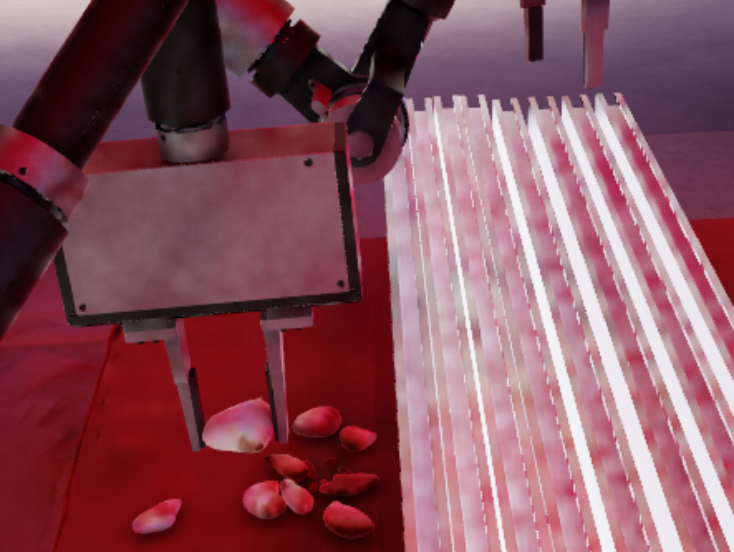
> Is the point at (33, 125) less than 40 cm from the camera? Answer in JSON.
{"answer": false}
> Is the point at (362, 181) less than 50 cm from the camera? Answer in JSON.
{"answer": false}
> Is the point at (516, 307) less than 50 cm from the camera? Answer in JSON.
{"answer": false}
